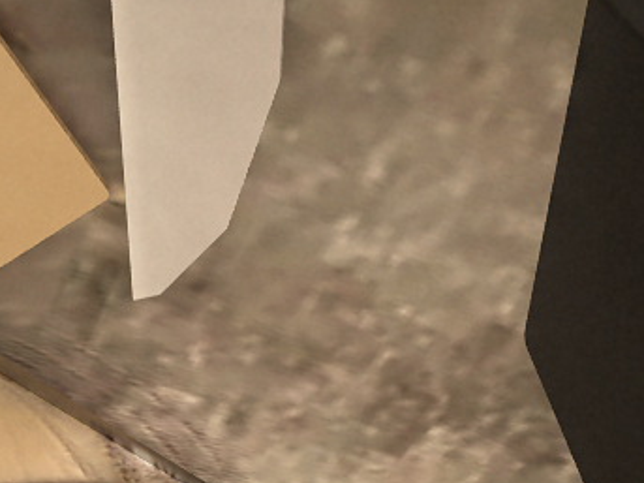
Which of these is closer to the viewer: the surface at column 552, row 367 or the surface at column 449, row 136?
The surface at column 552, row 367

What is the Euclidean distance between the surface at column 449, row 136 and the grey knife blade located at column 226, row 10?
3.3 cm

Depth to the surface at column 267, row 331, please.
15.1 cm

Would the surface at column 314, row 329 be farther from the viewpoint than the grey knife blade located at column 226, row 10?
Yes

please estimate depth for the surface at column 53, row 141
12.4 cm

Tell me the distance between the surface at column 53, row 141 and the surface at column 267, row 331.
4.3 cm

